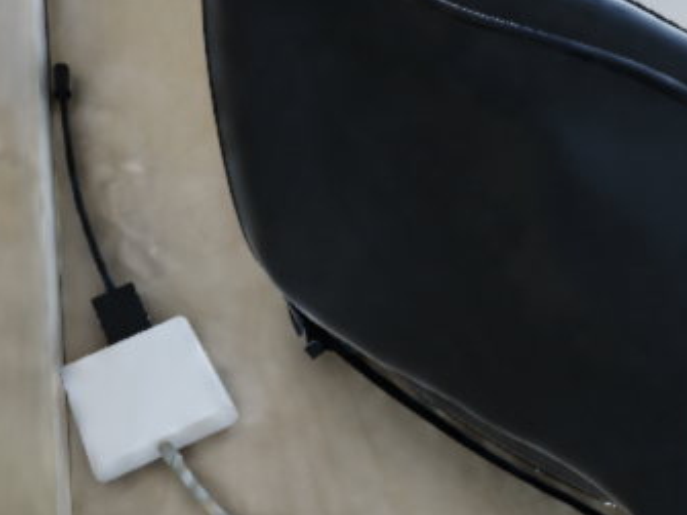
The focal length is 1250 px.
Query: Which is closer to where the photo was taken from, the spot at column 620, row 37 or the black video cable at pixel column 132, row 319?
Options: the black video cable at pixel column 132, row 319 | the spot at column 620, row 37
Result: the spot at column 620, row 37
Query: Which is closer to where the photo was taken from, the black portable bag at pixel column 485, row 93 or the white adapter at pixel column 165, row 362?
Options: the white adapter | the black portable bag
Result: the black portable bag
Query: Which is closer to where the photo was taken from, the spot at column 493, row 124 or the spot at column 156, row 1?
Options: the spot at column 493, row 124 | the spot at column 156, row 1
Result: the spot at column 493, row 124
